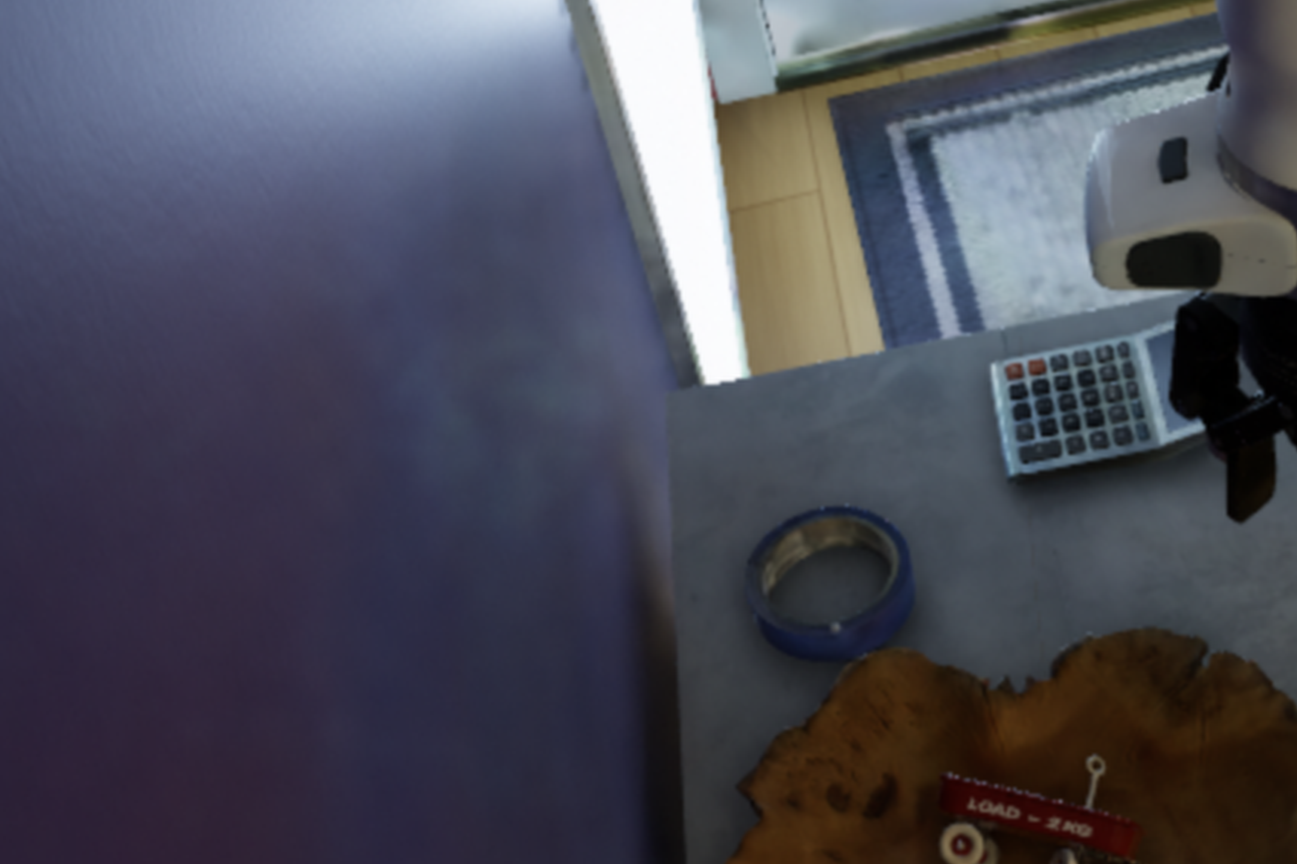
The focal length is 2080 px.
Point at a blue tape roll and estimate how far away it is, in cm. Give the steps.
Pixel: (773, 624)
Endpoints: (753, 612), (908, 556)
Size in pixels = sqrt((908 - 753)^2 + (612 - 556)^2) = 165 px
Actual size ≈ 9.2 cm
Distance = focal length * actual size / size in pixels = 2080 * 9.2 / 165 = 116.0 cm
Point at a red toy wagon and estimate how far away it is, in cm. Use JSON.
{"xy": [975, 856], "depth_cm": 98.6}
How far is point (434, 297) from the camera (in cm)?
83.9
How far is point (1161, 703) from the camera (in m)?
1.058
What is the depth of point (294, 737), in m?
0.546
